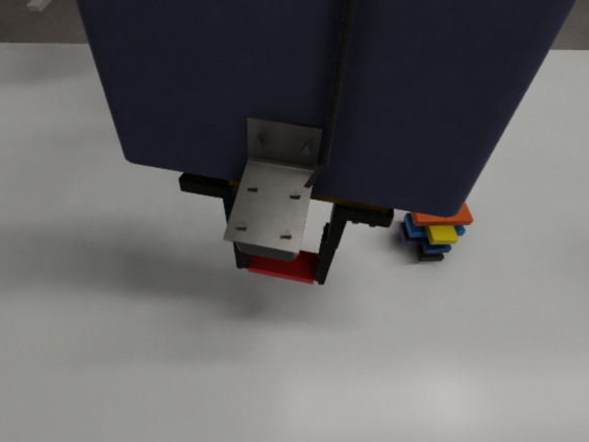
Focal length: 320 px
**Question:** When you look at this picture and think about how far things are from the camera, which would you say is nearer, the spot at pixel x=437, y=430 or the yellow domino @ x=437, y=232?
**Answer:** The spot at pixel x=437, y=430

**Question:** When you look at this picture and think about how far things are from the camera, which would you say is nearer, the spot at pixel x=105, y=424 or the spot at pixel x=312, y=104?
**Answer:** The spot at pixel x=312, y=104

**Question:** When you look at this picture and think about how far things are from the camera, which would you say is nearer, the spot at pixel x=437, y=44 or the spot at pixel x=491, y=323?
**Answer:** The spot at pixel x=437, y=44

